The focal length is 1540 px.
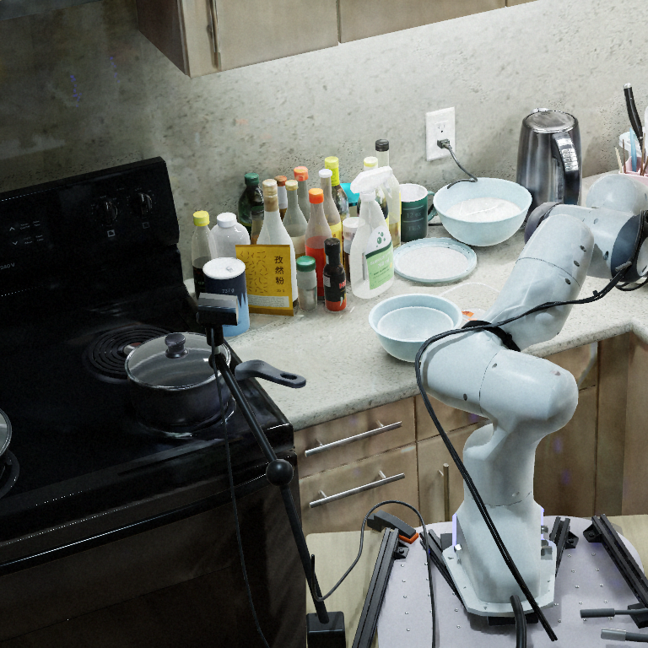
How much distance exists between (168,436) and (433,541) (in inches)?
20.83

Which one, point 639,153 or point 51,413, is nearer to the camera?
point 51,413

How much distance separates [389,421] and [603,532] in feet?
1.967

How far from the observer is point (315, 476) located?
9.937 ft

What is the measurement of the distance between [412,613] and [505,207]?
1.292m

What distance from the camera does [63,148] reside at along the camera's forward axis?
122.78 inches

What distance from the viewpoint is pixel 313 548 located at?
8.664 feet

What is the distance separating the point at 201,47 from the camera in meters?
2.816

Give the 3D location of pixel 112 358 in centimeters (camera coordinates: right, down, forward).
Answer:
(-41.4, 6.7, 301.1)

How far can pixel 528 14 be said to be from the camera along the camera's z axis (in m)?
3.430

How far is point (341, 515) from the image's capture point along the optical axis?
3.104 metres

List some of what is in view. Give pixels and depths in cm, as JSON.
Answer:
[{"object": "light blue bowl", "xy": [462, 193], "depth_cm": 351.7}, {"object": "round shallow disc", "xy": [409, 260], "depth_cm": 339.4}, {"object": "glass lid", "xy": [148, 360], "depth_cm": 280.3}]

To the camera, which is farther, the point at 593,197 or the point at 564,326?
the point at 564,326

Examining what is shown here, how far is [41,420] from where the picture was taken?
2.857 metres

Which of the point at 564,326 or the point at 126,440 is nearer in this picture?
the point at 126,440

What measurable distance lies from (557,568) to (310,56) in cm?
127.7

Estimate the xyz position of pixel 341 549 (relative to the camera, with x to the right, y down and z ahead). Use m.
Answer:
(0.030, 0.386, 2.632)

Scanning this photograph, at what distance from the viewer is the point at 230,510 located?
2.799 meters
